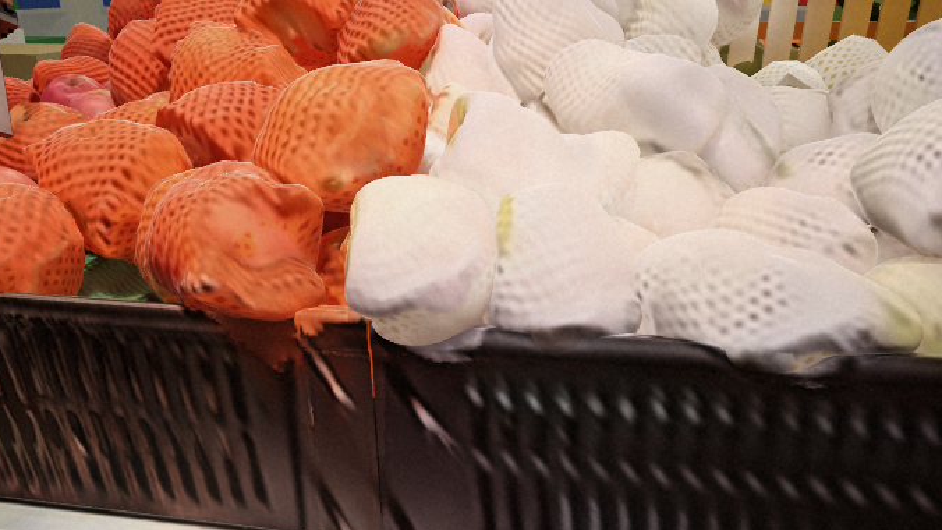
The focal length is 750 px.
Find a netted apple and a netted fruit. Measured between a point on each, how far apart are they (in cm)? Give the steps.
Netted apple: at (225, 236), depth ≈ 38.9 cm
Netted fruit: at (776, 308), depth ≈ 35.5 cm
Offset in the image plane ≈ 27.2 cm
Depth offset = 38.9 − 35.5 = 3.4 cm
Straight-line distance = √(offset in the image plane² + depth offset²) = √(27.2² + 3.4²) = 27.4 cm
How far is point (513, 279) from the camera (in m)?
0.379
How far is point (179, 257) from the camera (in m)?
0.393
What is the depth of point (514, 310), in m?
0.382
